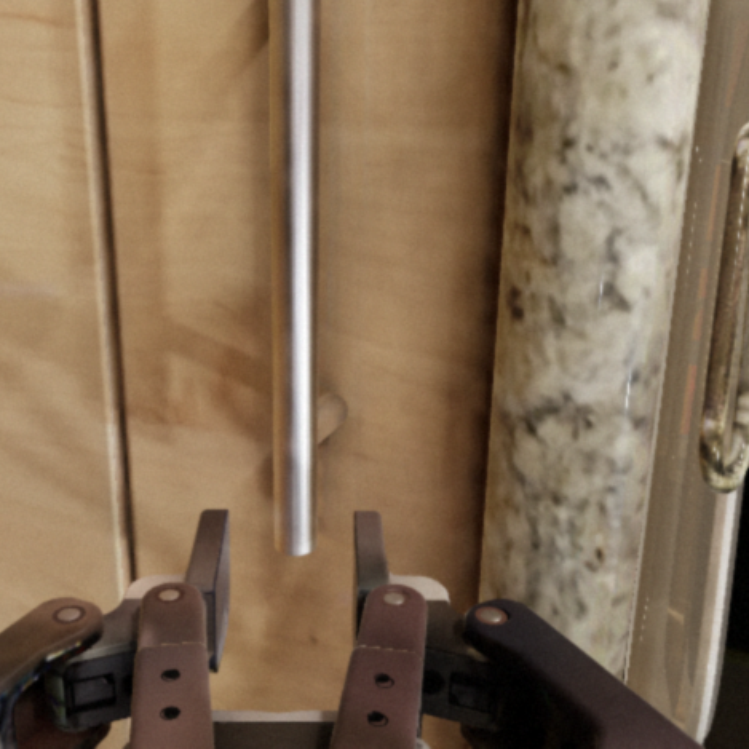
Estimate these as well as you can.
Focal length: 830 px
**Which way to the point at column 419, row 261 from the tool tip, left or right?**
Right.

**Would you say the point at column 291, row 345 is less than 10 cm from the gripper's fingertips? Yes or no?**
Yes.

**Need the vertical delta between the gripper's pointing axis and the point at column 419, row 261 in tool coordinates.**
Up 6.7 cm.

**What is the full left/right, up/down, forward/back move of the jaws toward the point at column 277, row 208?**
Left 0.3 cm, up 8.2 cm and forward 1.1 cm.

**What is the depth gap between the gripper fingertips and the point at column 419, row 261, along the approach direction only?**
Around 2.9 cm.

